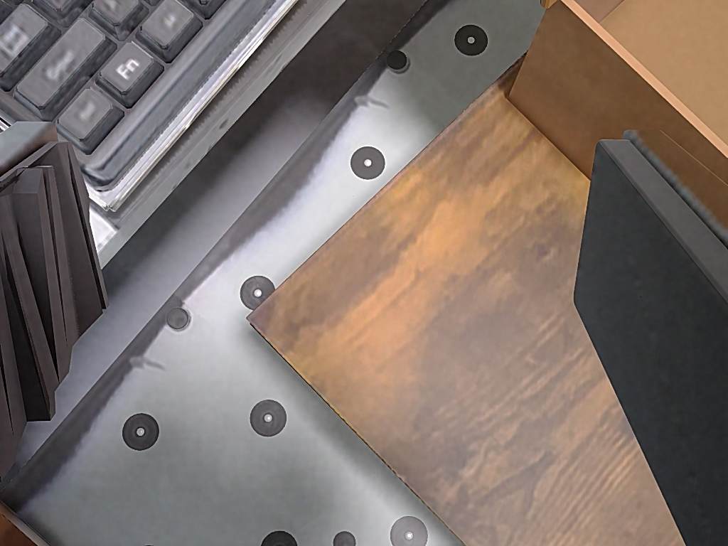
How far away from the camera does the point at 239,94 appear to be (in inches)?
14.41

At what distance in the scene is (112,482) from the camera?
44.7 centimetres

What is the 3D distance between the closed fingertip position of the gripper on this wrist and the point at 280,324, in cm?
25.5

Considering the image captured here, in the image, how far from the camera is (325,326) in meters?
0.339

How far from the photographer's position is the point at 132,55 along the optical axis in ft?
1.019

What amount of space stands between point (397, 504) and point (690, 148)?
256mm

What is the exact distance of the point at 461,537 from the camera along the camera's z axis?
32.4 centimetres

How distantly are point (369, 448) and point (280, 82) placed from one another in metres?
0.389

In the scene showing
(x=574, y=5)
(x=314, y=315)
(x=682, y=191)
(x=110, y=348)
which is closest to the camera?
(x=682, y=191)

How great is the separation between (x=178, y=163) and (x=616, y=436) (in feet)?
0.714

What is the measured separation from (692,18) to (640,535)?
0.222 m

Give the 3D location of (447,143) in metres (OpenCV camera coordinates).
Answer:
(0.036, -0.056, 0.354)

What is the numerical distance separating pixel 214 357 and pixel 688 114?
0.943 ft

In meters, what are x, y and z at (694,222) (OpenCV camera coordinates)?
(0.026, -0.004, 0.064)

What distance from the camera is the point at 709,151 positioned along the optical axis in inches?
10.64

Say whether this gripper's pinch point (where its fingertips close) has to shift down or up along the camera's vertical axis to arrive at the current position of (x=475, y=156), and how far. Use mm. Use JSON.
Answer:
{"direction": "up", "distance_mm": 44}

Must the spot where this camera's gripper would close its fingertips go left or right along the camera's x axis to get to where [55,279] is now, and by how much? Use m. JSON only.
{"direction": "left", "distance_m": 0.026}

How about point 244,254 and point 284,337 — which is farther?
point 244,254

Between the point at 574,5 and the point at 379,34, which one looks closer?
the point at 574,5

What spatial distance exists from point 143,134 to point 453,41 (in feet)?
0.790

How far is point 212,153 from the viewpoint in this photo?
71.3 cm

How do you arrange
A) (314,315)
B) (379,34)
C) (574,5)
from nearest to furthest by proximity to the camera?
(574,5) → (314,315) → (379,34)

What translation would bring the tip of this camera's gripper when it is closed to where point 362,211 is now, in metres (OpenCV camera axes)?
(0.002, -0.020, 0.260)

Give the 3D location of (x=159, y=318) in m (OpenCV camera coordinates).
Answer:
(-0.115, 0.026, 0.464)

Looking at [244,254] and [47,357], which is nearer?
[47,357]

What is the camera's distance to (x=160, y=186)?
1.182 feet

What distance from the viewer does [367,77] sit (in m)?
0.491
